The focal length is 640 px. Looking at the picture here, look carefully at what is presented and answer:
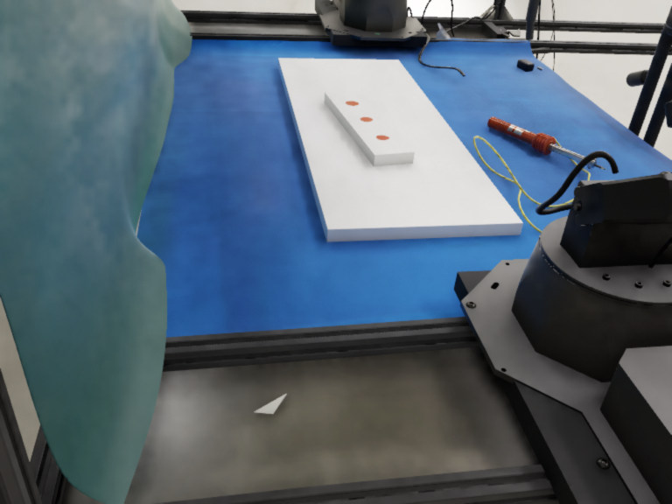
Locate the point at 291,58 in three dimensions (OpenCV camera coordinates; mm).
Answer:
(-82, -360, 1195)

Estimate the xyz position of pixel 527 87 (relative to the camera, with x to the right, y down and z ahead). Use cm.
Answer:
(34.1, -29.5, 115.0)

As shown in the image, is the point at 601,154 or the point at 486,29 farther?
the point at 486,29

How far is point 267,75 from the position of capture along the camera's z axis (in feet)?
3.638

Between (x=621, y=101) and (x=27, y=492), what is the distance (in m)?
1.906

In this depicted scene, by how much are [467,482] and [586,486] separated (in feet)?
0.245

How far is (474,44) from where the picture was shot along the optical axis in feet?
4.261

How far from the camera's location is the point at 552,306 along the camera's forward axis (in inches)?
19.01

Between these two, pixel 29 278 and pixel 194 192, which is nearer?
pixel 29 278

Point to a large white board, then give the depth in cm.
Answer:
(364, 212), 71.4 cm

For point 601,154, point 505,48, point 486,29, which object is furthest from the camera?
point 486,29

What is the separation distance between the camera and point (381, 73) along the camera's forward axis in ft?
3.629

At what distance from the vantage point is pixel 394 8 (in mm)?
1228

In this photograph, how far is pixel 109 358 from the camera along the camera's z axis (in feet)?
1.497

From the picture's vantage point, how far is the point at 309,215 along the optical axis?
73.1cm

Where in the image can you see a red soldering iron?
(500, 125)

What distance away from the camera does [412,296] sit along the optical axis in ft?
2.029

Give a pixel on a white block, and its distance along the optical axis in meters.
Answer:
(382, 140), 0.838 meters

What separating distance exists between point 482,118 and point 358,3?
15.27 inches

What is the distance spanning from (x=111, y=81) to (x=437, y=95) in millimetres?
628
